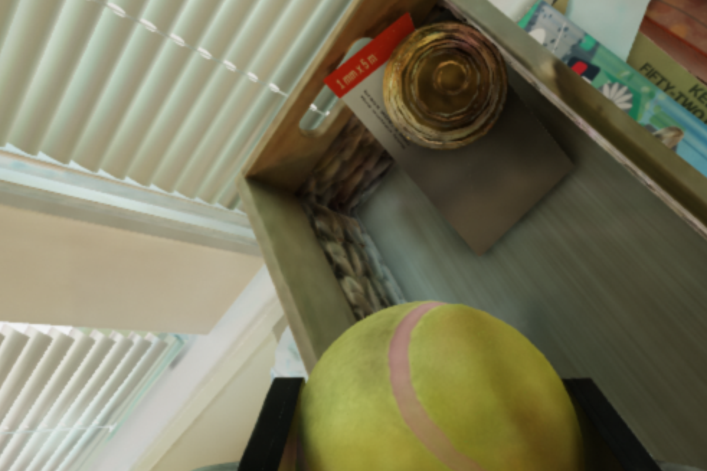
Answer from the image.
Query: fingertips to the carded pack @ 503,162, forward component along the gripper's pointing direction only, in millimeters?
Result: Along where the gripper points, the separation between its tips and the carded pack @ 503,162 is 202 millimeters.
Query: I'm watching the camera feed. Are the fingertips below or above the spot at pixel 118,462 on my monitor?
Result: The fingertips appear above the spot at pixel 118,462 in the picture.
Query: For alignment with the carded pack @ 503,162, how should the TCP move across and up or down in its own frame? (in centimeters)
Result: The in-plane displacement from the gripper axis to the carded pack @ 503,162 amounts to 6.4 centimeters right and 3.9 centimeters up.
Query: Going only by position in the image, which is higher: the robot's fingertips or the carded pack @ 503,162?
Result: The carded pack @ 503,162 is higher in the image.
